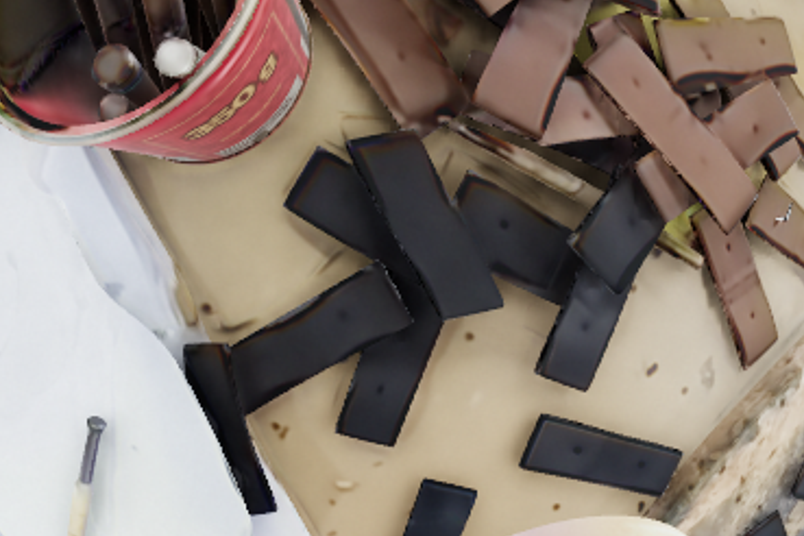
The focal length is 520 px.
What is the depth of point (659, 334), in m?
0.16
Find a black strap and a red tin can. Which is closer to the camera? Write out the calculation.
Black strap: at (378, 317), depth ≈ 14.6 cm
Red tin can: at (5, 33), depth ≈ 7.8 cm
Depths: 7.8 < 14.6
Closer to the camera: red tin can
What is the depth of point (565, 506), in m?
0.18
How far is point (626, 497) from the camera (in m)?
0.18
